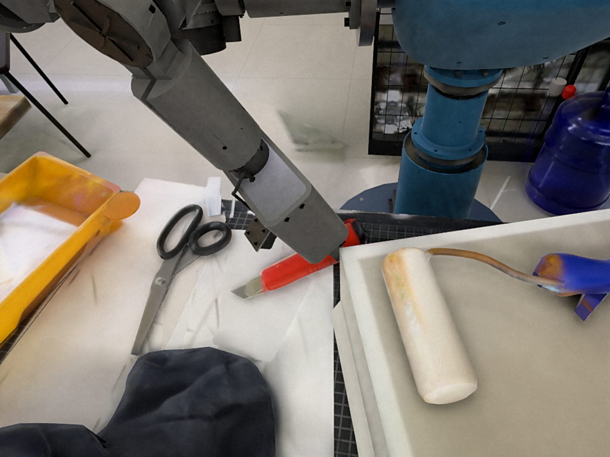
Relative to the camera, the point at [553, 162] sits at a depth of 141.5 centimeters.
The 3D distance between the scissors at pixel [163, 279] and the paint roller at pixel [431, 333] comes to 32.0 centimeters.
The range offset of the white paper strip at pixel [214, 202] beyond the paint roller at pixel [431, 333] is 28.7 centimeters.
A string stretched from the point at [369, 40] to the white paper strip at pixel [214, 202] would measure 27.2 centimeters.
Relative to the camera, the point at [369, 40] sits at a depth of 46.9 centimeters.
